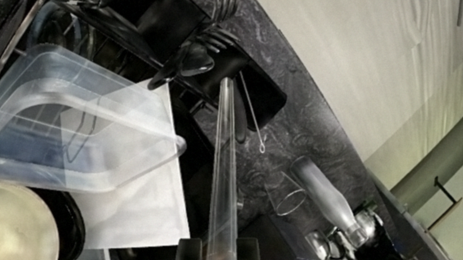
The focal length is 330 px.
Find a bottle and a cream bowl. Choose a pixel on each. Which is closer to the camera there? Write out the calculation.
Bottle: at (313, 177), depth: about 76.6 cm
Cream bowl: at (10, 242), depth: about 35.0 cm
Depths: 35.0 < 76.6
Answer: cream bowl
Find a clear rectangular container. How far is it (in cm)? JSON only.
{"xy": [55, 93], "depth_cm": 17.9}
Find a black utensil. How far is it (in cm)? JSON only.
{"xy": [172, 67], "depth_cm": 20.1}
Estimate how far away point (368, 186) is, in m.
1.240
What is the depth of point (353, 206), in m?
1.312
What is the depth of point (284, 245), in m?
0.854
